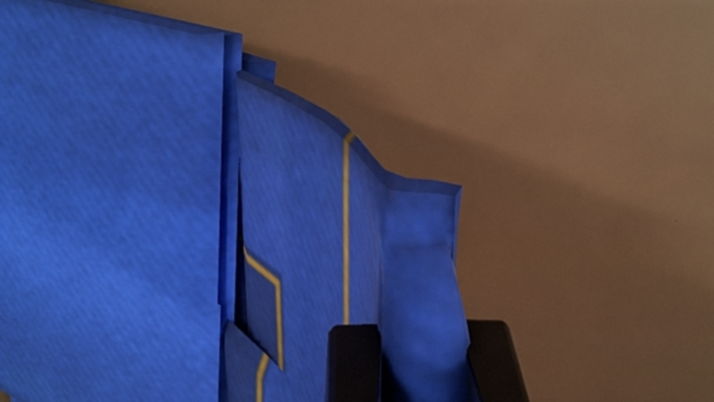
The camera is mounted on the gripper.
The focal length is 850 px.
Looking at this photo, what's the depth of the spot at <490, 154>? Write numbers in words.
twenty-seven centimetres
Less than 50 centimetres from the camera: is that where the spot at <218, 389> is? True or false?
true
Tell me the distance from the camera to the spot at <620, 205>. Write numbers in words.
twenty-eight centimetres
